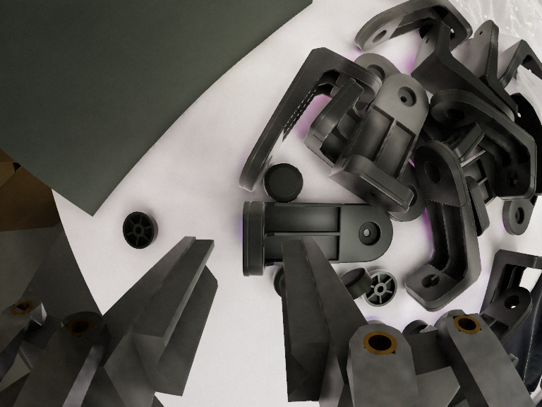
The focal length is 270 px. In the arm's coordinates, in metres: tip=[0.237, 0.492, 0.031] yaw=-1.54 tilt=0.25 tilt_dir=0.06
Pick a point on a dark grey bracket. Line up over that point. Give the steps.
Dark grey bracket: pixel (434, 169)
Going straight down, the gripper lands at: (250, 259)
Error right in the image ≈ 0.100 m
Error up in the image ≈ 0.043 m
Image right, in the arm's axes = (cos(yaw), sin(yaw)) = (cos(-1.54), sin(-1.54)) = (0.031, -1.000)
Image up, in the arm's axes = (-sin(yaw), cos(yaw)) = (1.000, 0.031)
Move = error right × image right + error up × image up = 0.100 × (0.031, -1.000) + 0.043 × (1.000, 0.031) = (0.046, -0.099) m
New position = tip + move = (0.237, 0.492) + (0.046, -0.099) = (0.283, 0.393) m
Length of the move = √(0.046² + (-0.099)²) = 0.109 m
Lined up to begin with (within 0.02 m)? 0.109 ≥ 0.02, so no
